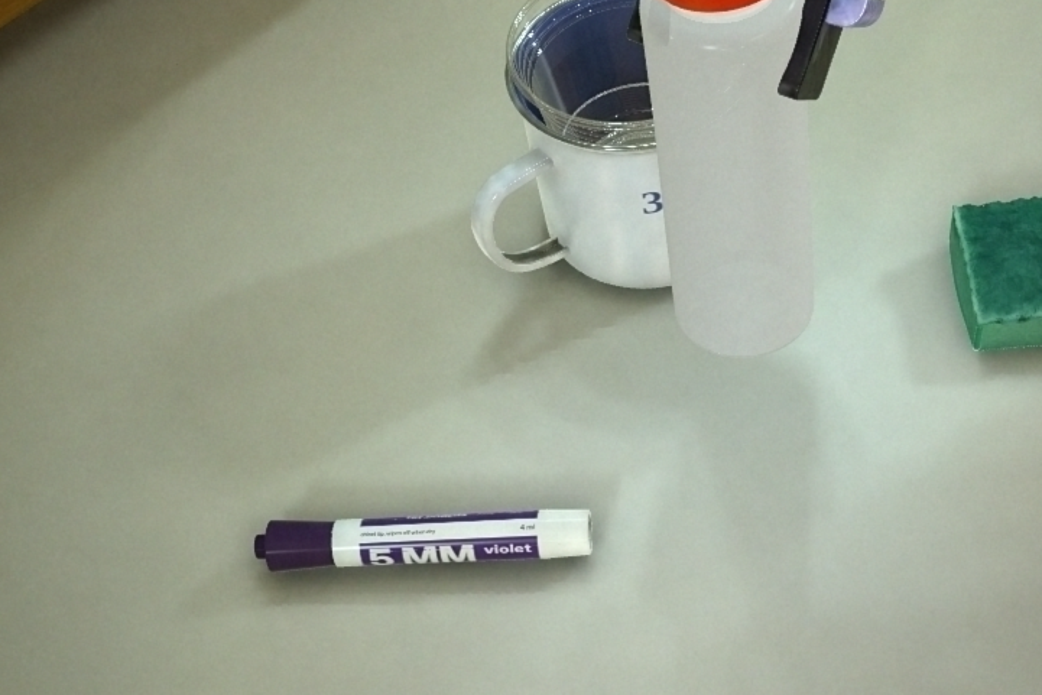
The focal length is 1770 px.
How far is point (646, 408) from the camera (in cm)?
68.0
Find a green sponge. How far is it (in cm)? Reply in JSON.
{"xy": [1022, 266], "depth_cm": 68.6}
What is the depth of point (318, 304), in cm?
73.1
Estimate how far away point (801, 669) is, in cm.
60.0
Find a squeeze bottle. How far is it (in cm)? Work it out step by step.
Pixel: (730, 213)
Edges: (659, 173), (809, 155)
Span in pixels = √((809 - 659)² + (173 - 155)²) = 151 px
Actual span ≈ 5.1 cm
Distance from the camera = focal length × actual span / span in pixels = 1770 × 5.1 / 151 = 59.8 cm
